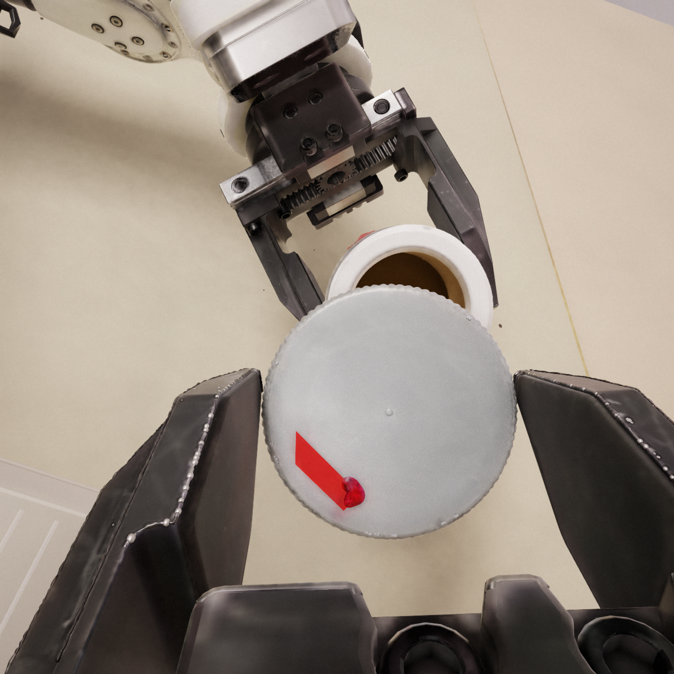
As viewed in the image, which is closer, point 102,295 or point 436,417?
point 436,417

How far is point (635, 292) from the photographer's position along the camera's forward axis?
0.395 m

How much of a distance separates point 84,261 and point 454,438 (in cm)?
22.8

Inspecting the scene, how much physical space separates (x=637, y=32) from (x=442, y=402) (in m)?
0.748

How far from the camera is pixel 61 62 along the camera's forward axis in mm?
328

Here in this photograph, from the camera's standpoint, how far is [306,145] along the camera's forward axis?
7.47 inches

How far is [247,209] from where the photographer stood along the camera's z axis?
206 mm

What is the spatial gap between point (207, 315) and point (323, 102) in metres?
0.126

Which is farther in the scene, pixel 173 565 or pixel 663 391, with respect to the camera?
pixel 663 391

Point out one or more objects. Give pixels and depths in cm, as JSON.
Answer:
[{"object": "grey jar lid", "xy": [385, 433], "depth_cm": 10.3}]

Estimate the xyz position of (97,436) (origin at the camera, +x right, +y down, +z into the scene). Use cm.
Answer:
(-10.2, 4.2, 22.9)

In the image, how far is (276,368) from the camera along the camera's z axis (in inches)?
4.12

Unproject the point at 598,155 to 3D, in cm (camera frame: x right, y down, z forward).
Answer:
(23.2, -16.1, 47.6)

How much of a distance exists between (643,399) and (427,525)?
47mm

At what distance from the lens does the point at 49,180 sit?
0.284 meters

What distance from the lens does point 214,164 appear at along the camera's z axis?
327 millimetres

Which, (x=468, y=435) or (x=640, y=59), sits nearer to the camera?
(x=468, y=435)

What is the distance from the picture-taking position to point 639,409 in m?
0.072
